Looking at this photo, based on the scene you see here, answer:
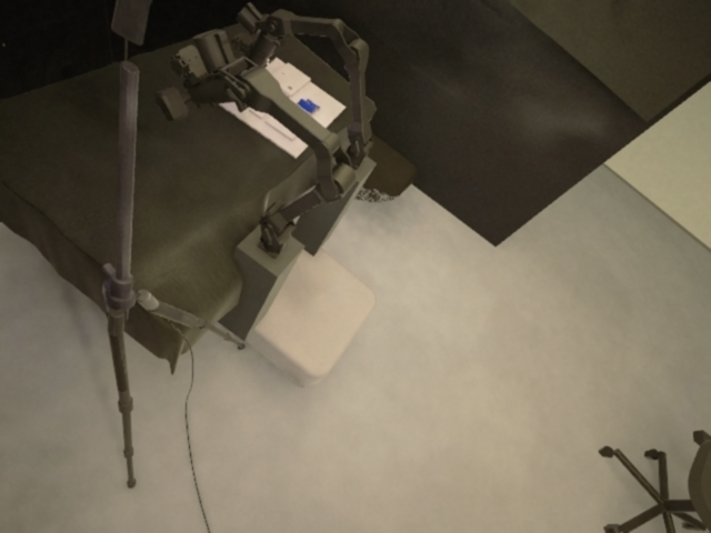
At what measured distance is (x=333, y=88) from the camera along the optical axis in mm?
1626

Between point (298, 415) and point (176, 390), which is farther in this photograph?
point (298, 415)

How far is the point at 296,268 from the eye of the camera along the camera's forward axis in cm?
176.9

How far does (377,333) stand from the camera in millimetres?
2034

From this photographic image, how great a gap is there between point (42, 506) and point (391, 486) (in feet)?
3.983

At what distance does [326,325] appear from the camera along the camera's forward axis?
5.549 ft

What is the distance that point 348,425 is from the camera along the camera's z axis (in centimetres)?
175.3

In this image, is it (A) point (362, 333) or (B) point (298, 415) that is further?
(A) point (362, 333)

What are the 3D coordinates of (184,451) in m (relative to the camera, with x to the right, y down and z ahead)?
(-0.617, 0.669, 1.473)

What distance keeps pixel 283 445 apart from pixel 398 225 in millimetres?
1388

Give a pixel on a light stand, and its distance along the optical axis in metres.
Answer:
[123, 24], 0.471 metres

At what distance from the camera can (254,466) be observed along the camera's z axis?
1.537 metres

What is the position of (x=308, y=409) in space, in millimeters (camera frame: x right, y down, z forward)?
(-199, 603, 1720)

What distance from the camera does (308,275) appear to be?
5.822ft

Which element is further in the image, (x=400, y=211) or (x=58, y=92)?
(x=400, y=211)

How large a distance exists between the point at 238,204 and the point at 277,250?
18.9cm

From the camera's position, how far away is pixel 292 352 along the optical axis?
5.179 feet

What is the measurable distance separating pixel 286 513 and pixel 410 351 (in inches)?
35.87
